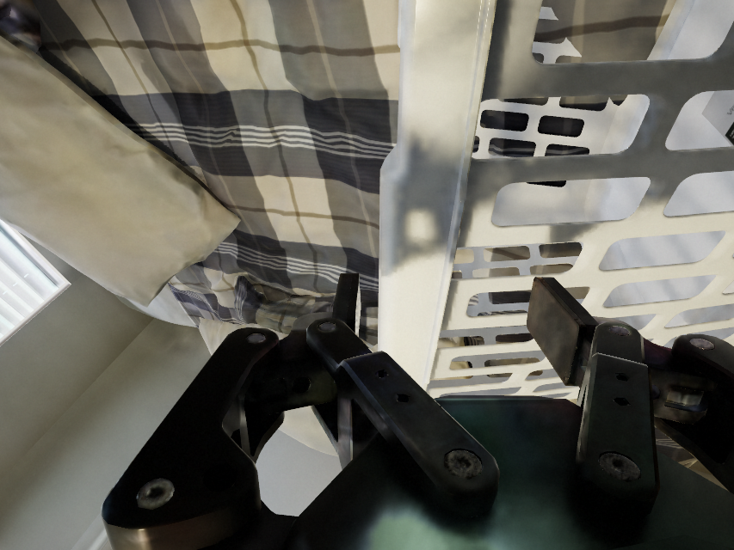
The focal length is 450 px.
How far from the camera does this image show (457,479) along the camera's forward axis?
0.069m

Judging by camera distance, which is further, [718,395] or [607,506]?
[718,395]

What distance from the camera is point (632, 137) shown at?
1.534 ft

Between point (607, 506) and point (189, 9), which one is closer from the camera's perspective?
point (607, 506)

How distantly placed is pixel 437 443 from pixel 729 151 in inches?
6.76

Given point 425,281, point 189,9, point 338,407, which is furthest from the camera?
point 189,9

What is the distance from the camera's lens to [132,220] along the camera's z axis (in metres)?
0.932

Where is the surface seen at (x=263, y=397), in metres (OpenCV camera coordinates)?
(-0.027, 0.032, 0.117)

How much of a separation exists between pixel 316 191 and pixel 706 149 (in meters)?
0.681

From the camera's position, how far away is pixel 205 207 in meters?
0.932

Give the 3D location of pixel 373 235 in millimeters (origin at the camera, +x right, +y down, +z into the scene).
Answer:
(12, -71, 799)

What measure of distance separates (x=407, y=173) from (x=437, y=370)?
0.178m

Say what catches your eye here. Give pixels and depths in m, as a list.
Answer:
- cream pillow (138, 225): 0.939 m

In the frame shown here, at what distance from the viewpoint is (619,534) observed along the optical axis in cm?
6.8

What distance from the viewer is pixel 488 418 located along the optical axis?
9.1 cm

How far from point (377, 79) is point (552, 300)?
504 mm

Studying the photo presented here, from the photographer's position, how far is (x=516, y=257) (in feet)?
2.169

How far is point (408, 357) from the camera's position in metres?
0.222
